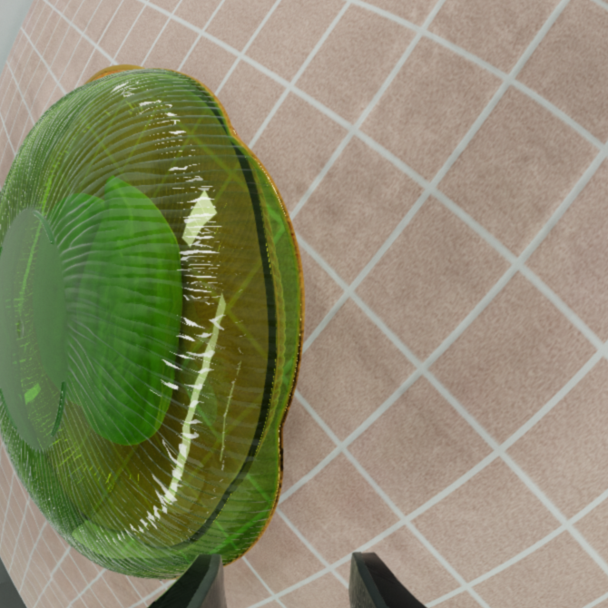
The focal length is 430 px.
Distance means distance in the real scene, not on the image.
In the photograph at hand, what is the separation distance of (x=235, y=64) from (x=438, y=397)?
0.173 metres

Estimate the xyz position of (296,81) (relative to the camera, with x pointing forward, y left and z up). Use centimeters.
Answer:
(16.6, 0.3, 9.5)

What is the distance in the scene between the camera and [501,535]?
0.419 feet

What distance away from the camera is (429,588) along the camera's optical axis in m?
0.143

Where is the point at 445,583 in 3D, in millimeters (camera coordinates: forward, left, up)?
(140, -57, -112)

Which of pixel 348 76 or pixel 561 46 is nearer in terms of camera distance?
pixel 561 46

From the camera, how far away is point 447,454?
138 millimetres

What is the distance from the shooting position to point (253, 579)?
193 millimetres

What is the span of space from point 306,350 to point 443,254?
66 mm

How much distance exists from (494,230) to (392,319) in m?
0.047

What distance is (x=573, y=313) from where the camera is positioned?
0.377ft

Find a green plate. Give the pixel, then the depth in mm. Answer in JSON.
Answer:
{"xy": [148, 239], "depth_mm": 108}

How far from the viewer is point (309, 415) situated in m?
0.171

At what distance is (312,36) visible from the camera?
0.526ft

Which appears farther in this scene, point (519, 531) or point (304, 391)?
point (304, 391)

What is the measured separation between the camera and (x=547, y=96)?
0.112m

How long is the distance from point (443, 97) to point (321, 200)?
0.061 metres

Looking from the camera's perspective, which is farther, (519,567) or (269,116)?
(269,116)
